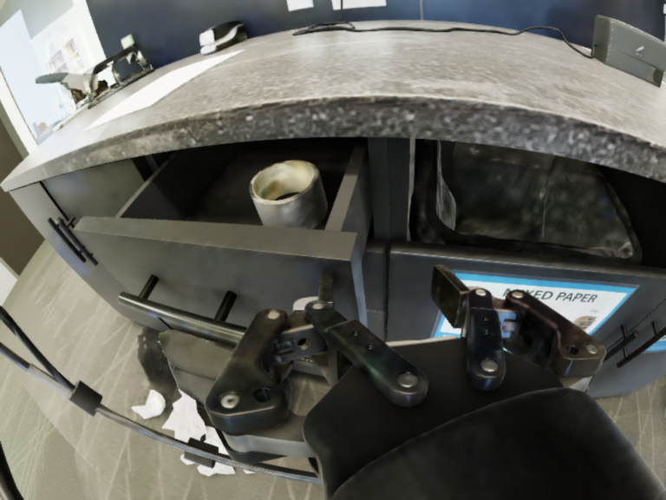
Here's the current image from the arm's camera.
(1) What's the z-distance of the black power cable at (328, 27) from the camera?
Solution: 0.450 meters
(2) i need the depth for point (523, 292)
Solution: 0.120 meters
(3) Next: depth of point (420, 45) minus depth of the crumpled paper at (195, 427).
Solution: -0.442 meters
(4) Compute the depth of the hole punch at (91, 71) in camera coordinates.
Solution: 0.622 meters
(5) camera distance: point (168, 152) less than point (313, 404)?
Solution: yes
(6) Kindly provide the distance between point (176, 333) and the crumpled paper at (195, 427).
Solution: 0.316 meters
